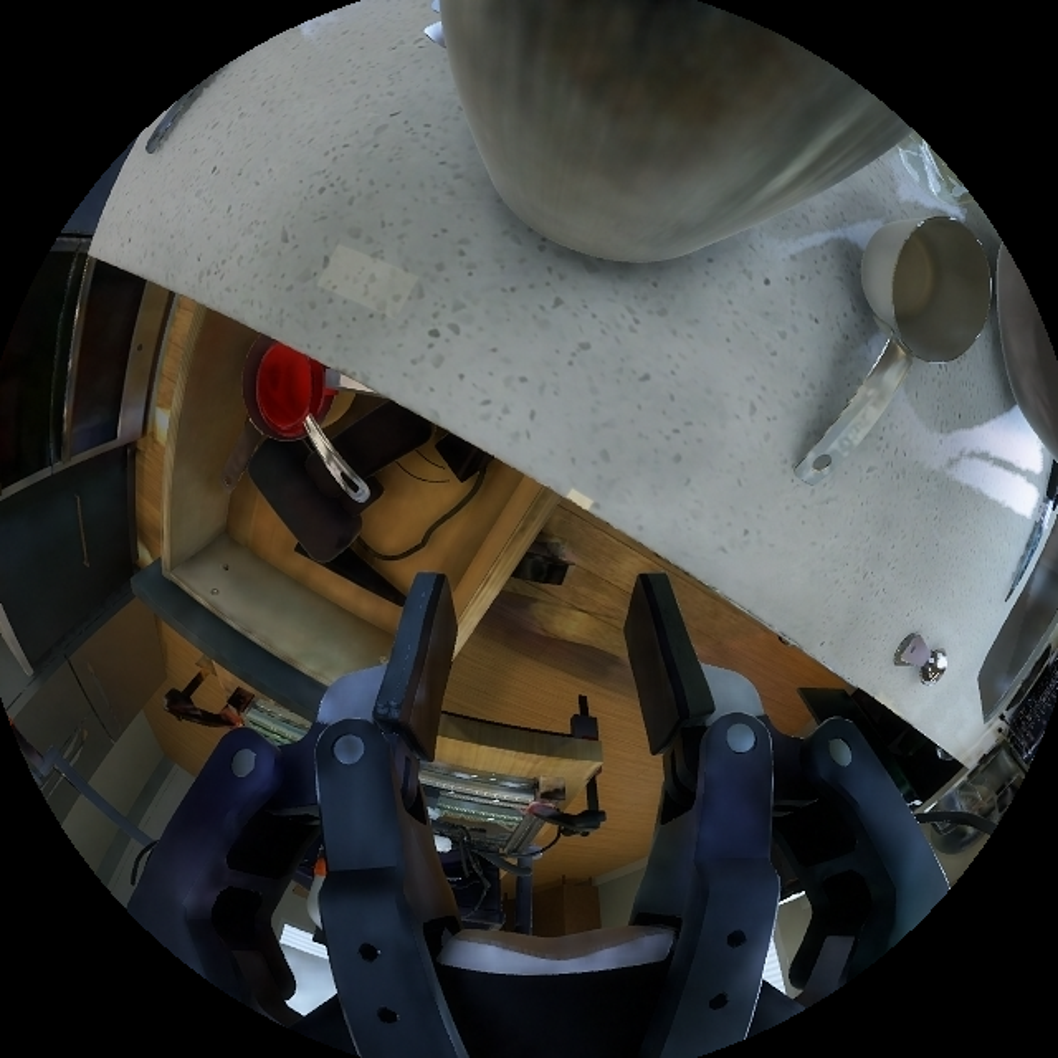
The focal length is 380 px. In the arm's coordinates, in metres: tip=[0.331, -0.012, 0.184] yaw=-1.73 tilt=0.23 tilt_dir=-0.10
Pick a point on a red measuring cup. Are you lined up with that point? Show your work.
Red measuring cup: at (288, 407)
Where the gripper would land: (536, 446)
Gap right in the picture: about -0.192 m
Gap up in the picture: about 0.039 m
Picture right, in the arm's axes = (cos(yaw), sin(yaw)) = (cos(-1.73), sin(-1.73)) = (-0.159, -0.987)
Picture up, in the arm's axes = (-sin(yaw), cos(yaw)) = (0.987, -0.159)
Move = gap right * picture right + gap up * picture up = -0.192 * (-0.159, -0.987) + 0.039 * (0.987, -0.159) = (0.069, 0.183) m
New position = tip + move = (0.331, -0.012) + (0.069, 0.183) = (0.400, 0.171) m
Length of the move = sqrt(0.069^2 + 0.183^2) = 0.196 m
Lined up (within 0.02 m)? 0.196 >= 0.02, so no
